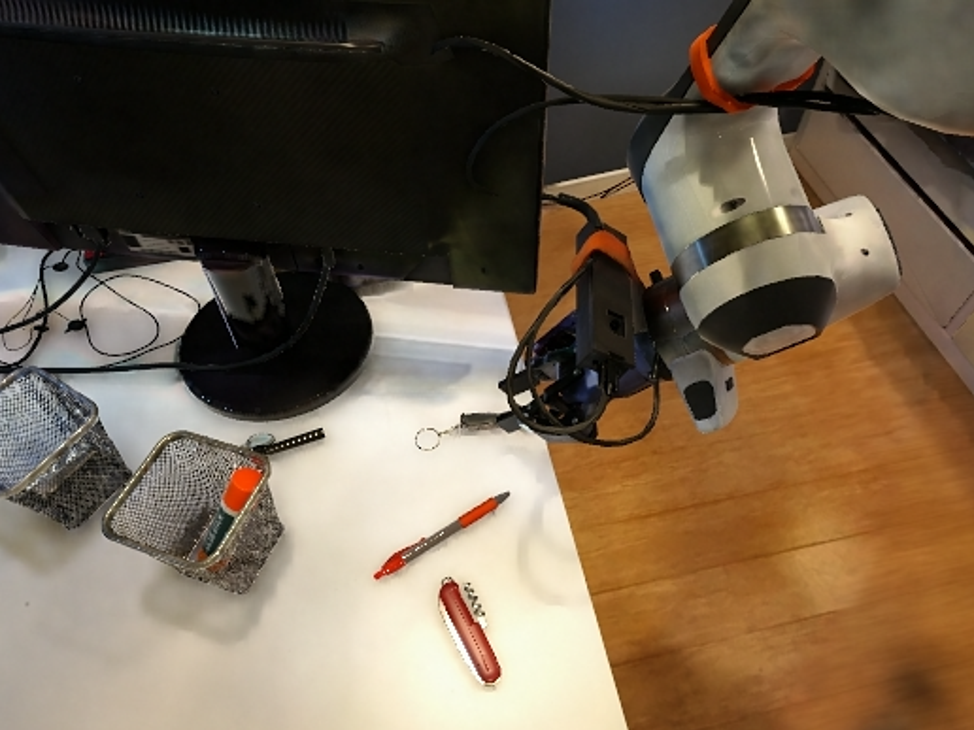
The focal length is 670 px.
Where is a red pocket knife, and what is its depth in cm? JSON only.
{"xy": [480, 653], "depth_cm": 54.2}
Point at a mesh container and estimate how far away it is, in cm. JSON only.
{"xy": [80, 506], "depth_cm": 59.8}
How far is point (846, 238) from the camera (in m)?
0.430
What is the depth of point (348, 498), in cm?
63.7
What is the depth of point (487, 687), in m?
0.543
